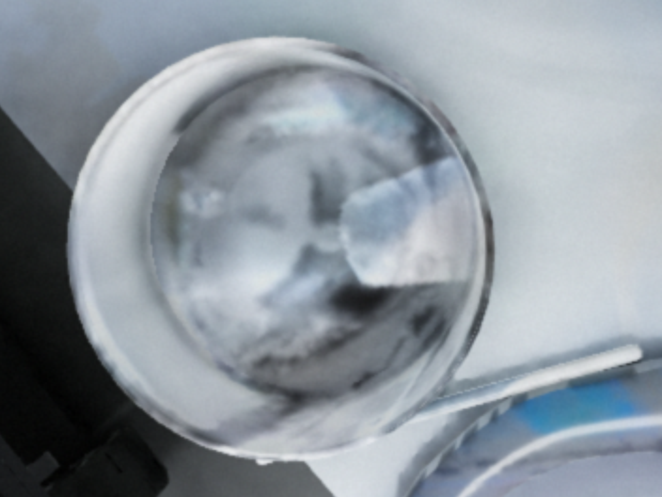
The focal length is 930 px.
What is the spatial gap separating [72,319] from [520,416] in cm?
60.2

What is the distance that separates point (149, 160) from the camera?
10.9 cm

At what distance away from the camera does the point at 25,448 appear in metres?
0.678

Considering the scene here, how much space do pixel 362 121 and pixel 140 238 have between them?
0.029 meters

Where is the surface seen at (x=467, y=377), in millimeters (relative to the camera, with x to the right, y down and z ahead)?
(17, 16, 112)

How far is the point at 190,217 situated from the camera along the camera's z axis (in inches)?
4.40

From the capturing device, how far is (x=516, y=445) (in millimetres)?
106

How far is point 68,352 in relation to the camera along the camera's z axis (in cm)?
67.8

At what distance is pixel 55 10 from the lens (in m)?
0.113

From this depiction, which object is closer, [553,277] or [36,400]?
[553,277]

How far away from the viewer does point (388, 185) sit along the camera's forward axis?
0.355 feet

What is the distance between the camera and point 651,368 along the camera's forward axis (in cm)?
10.4

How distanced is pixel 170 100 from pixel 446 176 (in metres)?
0.032

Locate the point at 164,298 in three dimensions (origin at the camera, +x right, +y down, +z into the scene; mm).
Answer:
(-19, 6, 113)

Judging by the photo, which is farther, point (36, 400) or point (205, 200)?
point (36, 400)
